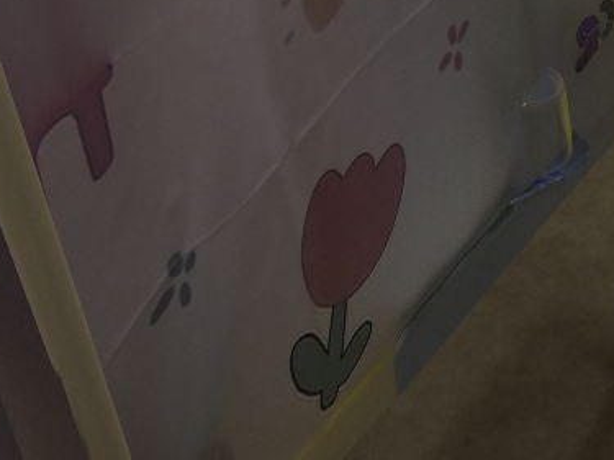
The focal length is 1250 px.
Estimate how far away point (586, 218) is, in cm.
226.3
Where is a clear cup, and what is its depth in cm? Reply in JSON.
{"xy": [537, 110], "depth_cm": 123.0}
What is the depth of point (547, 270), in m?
2.17
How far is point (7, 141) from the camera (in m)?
0.47
